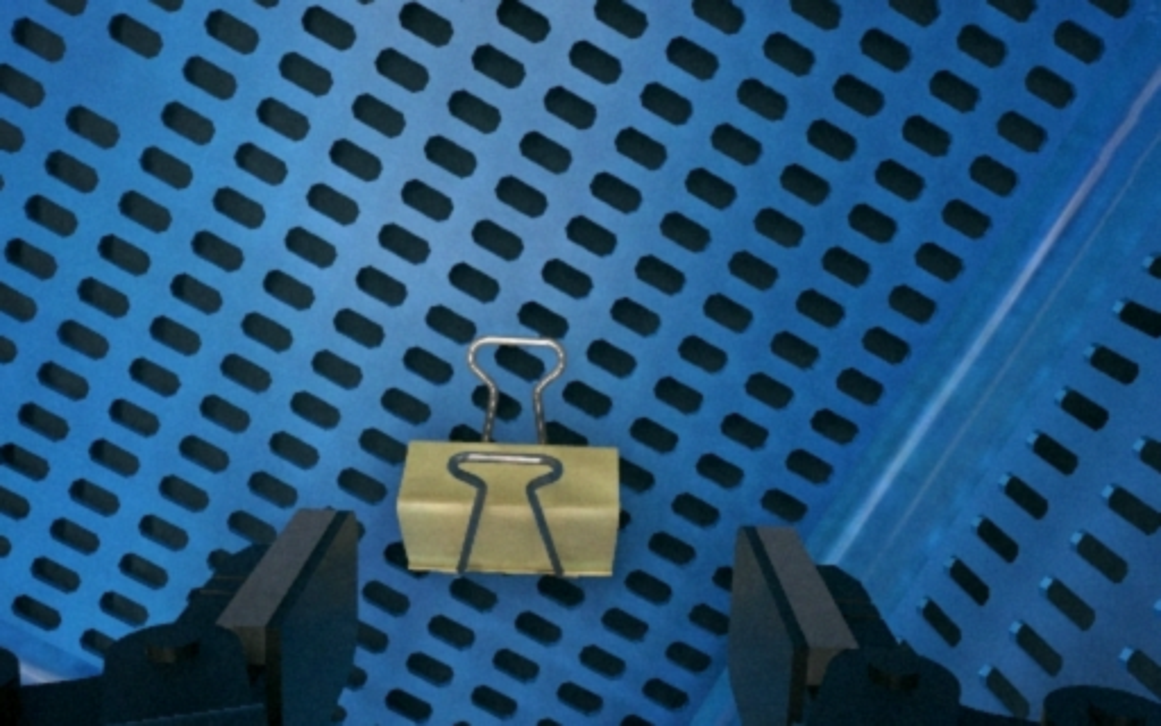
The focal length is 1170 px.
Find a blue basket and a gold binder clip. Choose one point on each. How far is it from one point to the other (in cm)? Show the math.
Blue basket: at (1078, 275), depth ≈ 17.3 cm
Gold binder clip: at (477, 502), depth ≈ 16.2 cm
Gap across the image ≈ 9.3 cm
Depth gap = 17.3 - 16.2 = 1.1 cm
Straight-line distance = √(gap across the image² + depth gap²) = √(9.3² + 1.1²) = 9.4 cm
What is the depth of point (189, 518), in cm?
18.5
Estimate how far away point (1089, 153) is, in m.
0.173
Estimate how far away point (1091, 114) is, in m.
0.172
